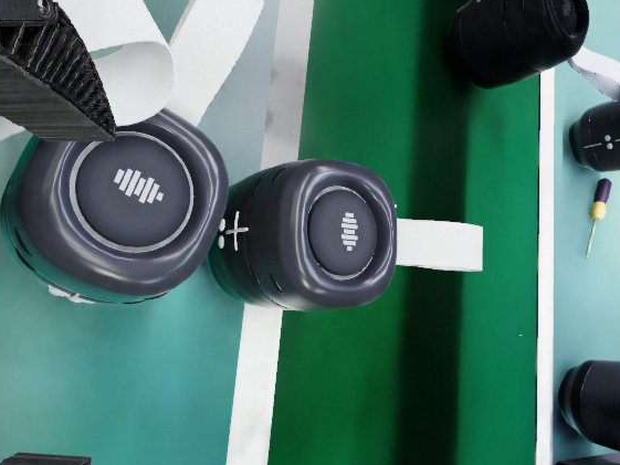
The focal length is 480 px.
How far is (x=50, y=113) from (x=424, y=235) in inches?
11.55

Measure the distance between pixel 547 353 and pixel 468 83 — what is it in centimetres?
40.8

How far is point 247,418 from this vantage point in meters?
0.429

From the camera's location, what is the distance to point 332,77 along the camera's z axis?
1.729 feet

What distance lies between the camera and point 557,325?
74.3cm

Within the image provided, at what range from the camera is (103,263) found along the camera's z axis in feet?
0.772

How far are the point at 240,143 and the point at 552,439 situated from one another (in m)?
0.619

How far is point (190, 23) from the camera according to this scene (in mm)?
264

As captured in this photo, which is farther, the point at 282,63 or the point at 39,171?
the point at 282,63

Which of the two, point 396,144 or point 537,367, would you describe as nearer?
point 396,144

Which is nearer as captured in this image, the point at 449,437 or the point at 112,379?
the point at 112,379

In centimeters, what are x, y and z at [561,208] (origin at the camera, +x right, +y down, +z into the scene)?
(40.1, -3.9, 78.2)

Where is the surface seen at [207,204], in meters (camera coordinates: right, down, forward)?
(-0.058, -0.016, 0.271)

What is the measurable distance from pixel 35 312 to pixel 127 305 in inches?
2.53

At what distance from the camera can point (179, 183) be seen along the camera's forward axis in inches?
10.59

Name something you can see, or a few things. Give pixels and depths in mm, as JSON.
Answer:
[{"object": "screwdriver", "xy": [594, 214], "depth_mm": 819}, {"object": "speaker", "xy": [544, 14], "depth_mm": 529}]

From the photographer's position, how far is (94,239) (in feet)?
0.780

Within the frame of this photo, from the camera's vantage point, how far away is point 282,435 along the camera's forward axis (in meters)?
0.452
